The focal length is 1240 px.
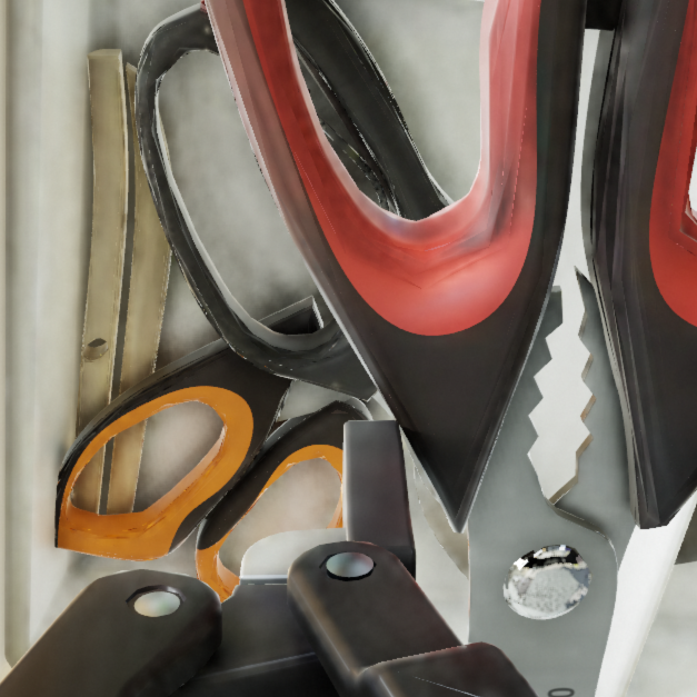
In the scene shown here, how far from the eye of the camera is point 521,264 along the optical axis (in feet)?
0.49

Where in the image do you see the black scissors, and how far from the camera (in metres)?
(191, 29), 0.294 metres

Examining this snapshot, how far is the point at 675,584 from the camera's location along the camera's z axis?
41.6cm

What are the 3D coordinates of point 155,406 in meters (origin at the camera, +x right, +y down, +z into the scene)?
(-0.056, 0.017, 0.357)

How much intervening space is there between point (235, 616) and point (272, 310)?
246 mm

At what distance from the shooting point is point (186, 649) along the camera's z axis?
0.11 metres

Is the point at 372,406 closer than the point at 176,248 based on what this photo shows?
No

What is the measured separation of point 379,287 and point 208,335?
0.736ft

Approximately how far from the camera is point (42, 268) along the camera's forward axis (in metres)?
0.32

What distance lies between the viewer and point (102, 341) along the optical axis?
37.0cm

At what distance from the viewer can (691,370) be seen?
0.516 feet

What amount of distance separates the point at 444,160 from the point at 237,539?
0.476ft

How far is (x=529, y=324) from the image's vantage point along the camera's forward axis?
0.508ft

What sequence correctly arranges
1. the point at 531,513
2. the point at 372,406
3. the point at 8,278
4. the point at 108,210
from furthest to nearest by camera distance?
the point at 372,406 > the point at 108,210 > the point at 8,278 > the point at 531,513

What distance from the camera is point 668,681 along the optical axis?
1.329 feet

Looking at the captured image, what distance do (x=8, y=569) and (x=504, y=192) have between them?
254mm

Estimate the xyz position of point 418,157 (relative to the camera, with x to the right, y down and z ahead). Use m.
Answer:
(0.018, -0.048, 0.314)

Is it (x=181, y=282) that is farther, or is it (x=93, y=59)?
(x=181, y=282)
